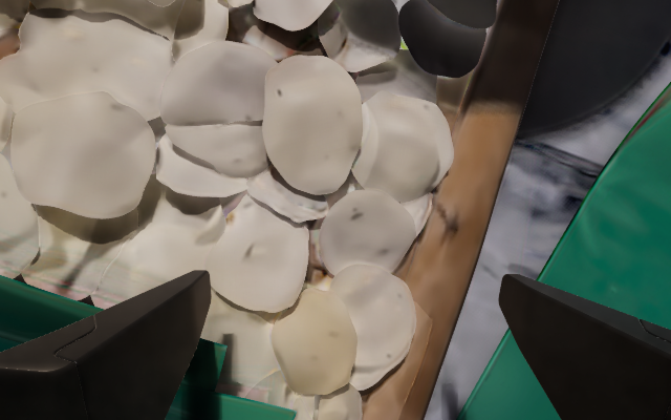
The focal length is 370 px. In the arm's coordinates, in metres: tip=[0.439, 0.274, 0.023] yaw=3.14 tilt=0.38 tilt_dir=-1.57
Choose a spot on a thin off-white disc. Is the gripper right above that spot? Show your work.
Thin off-white disc: pixel (324, 125)
Spot straight below the gripper: (345, 272)
Offset right in the picture ≈ -0.010 m
Offset up in the picture ≈ 0.061 m
Picture right, in the arm's axes = (cos(yaw), sin(yaw)) = (cos(3.14), sin(3.14)) = (-1.000, 0.002)
Picture up, in the arm's axes = (-sin(yaw), cos(yaw)) = (-0.002, -1.000)
Move = offset right × picture right + offset up × picture up = -0.010 × (-1.000, 0.002) + 0.061 × (-0.002, -1.000) = (0.010, -0.061) m
New position = tip + move = (0.439, 0.274) + (0.010, -0.061) = (0.449, 0.213) m
Length of the move = √(0.010² + (-0.061)²) = 0.062 m
Lined up (within 0.02 m)? 0.062 ≥ 0.02, so no
